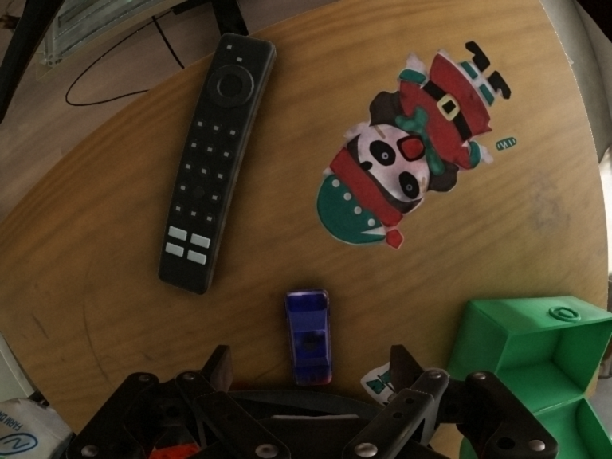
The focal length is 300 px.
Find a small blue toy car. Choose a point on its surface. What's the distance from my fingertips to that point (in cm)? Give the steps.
Where the fingertips would meet: pixel (311, 353), depth ~ 16.3 cm
Small blue toy car: pixel (311, 326), depth ~ 17.0 cm
Ahead = object depth - fingertip depth = 17.0 - 16.3 = 0.7 cm
Right of the fingertips ~ 0.0 cm
Down from the fingertips ~ -1.5 cm
Total distance = sqrt(ahead**2 + right**2 + down**2) = sqrt(0.7**2 + 0.0**2 + (-1.5)**2) = 1.7 cm
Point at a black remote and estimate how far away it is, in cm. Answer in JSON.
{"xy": [212, 123], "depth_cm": 14.7}
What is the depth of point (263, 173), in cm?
16.9
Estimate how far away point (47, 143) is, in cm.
102.7
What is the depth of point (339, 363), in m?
0.196
